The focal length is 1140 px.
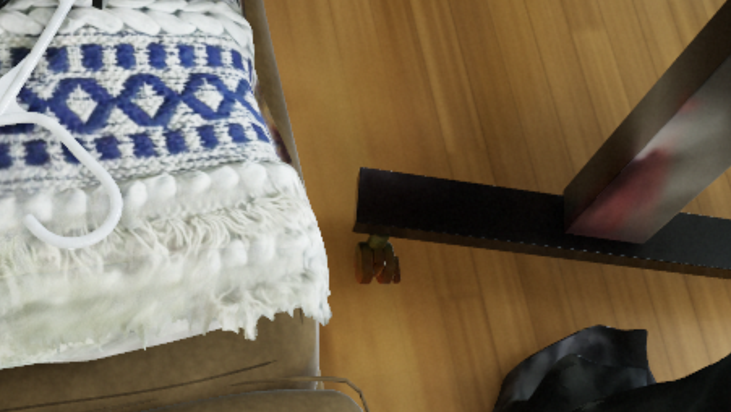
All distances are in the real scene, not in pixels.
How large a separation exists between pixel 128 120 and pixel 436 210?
0.627 meters

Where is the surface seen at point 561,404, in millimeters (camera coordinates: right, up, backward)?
(190, -192, -1082)

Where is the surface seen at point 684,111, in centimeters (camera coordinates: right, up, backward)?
(30.5, 9.1, -106.4)

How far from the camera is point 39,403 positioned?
82.6 cm

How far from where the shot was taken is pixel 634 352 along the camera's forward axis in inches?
51.65

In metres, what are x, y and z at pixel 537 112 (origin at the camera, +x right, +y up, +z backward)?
(0.237, 0.128, -1.550)

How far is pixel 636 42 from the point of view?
163.0 centimetres

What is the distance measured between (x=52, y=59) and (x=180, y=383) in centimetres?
25.5

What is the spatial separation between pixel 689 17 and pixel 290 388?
1036mm

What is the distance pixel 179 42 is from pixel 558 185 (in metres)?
0.824

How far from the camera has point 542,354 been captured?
1.341m

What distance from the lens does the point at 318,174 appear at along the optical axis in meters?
1.452

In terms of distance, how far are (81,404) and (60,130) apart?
22.5 cm

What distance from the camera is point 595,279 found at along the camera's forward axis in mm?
1463

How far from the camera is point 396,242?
1434mm

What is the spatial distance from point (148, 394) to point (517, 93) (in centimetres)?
85.3

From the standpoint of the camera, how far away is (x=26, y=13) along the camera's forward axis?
2.477 ft

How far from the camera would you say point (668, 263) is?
1367 millimetres
